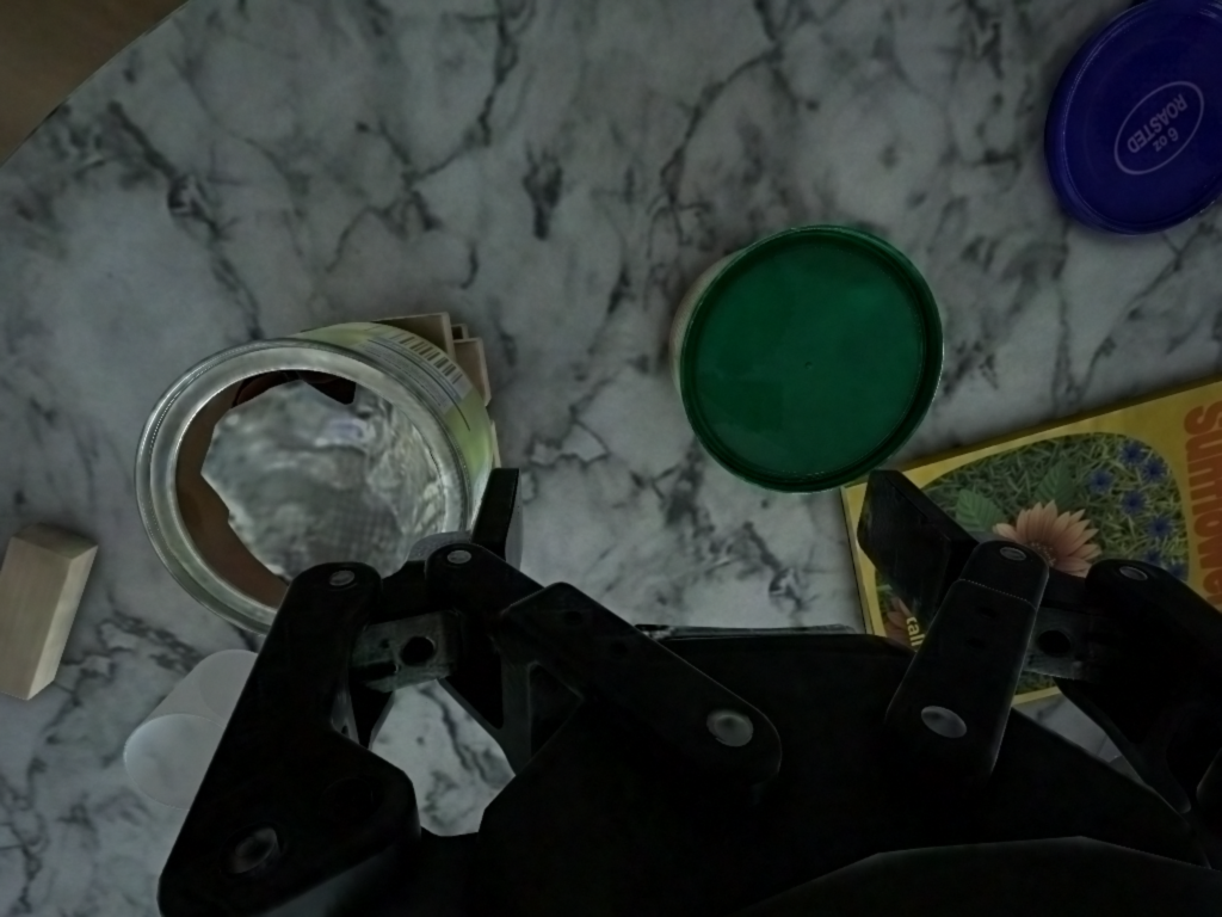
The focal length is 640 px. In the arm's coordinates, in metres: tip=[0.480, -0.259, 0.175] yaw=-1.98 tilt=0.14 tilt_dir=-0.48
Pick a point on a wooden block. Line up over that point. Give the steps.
Wooden block: at (42, 601)
Going straight down, the gripper lands at: (640, 400)
Offset right in the image ≈ -0.250 m
Offset up in the image ≈ -0.085 m
Image right, in the arm's axes = (cos(yaw), sin(yaw)) = (cos(-1.98), sin(-1.98)) = (-0.398, -0.917)
Image up, in the arm's axes = (-sin(yaw), cos(yaw)) = (0.917, -0.398)
Move = offset right × image right + offset up × image up = -0.250 × (-0.398, -0.917) + (-0.085) × (0.917, -0.398) = (0.022, 0.263) m
Goal = tip + move = (0.480, -0.259) + (0.022, 0.263) = (0.502, 0.004) m
Length of the move = √(0.022² + 0.263²) = 0.264 m
Lined up already (within 0.02 m)? 0.264 ≥ 0.02, so no
